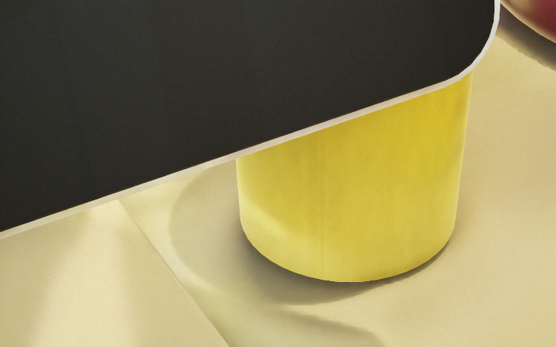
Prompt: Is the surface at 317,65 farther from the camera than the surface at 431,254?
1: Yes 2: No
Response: 2

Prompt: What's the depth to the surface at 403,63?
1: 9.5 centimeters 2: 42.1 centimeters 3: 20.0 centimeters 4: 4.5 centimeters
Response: 2

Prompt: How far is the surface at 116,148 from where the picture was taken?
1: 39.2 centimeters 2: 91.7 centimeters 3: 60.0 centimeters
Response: 1

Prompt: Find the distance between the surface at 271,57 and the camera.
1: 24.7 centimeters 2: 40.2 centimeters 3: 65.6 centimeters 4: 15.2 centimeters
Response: 2

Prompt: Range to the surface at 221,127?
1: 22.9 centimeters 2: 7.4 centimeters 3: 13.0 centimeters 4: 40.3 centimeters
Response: 4

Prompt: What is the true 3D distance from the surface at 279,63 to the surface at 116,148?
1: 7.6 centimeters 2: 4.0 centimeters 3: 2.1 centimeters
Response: 2

